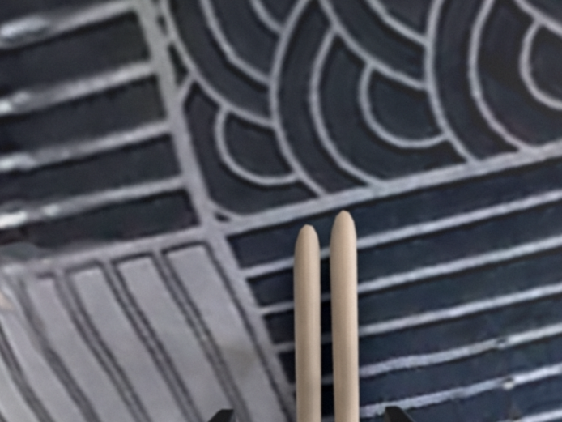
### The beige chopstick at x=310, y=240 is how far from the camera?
approximately 4.1 inches

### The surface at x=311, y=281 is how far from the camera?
approximately 4.2 inches

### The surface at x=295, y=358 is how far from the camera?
approximately 4.6 inches

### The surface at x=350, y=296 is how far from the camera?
approximately 4.3 inches

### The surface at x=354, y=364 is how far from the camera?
approximately 4.5 inches

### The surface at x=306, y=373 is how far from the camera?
approximately 4.5 inches

